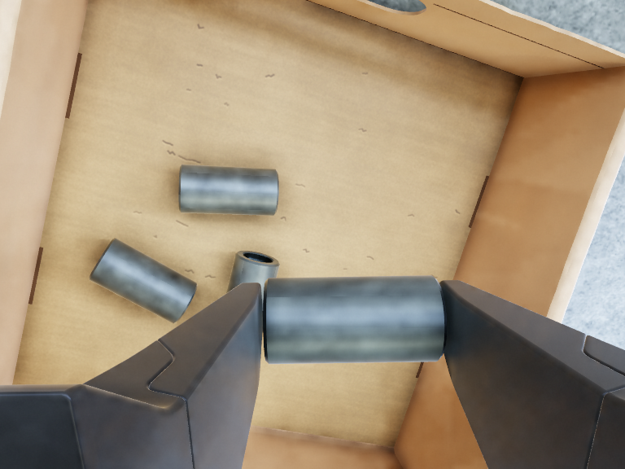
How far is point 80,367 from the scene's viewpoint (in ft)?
0.667

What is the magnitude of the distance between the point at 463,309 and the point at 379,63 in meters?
0.135

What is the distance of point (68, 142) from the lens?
0.602ft

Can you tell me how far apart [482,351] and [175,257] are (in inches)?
5.61

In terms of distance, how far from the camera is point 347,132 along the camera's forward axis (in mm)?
204

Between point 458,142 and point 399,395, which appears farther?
point 399,395

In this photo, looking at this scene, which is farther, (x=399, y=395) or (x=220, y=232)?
(x=399, y=395)

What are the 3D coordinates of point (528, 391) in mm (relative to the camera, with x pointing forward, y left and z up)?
(73, -31, -22)

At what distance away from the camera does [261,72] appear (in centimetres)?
19.2

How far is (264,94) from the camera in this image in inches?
7.64

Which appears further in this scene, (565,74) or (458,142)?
(458,142)

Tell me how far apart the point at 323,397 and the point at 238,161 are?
112 millimetres

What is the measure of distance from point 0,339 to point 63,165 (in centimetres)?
6.5

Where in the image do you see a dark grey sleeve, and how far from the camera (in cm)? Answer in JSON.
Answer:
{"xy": [410, 321], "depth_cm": 9.9}

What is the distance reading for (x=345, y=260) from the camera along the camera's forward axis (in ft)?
0.709

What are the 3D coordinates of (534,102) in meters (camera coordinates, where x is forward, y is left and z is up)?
(0.203, -0.088, 0.052)

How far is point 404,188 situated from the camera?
21.4 centimetres

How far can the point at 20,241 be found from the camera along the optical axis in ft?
0.542
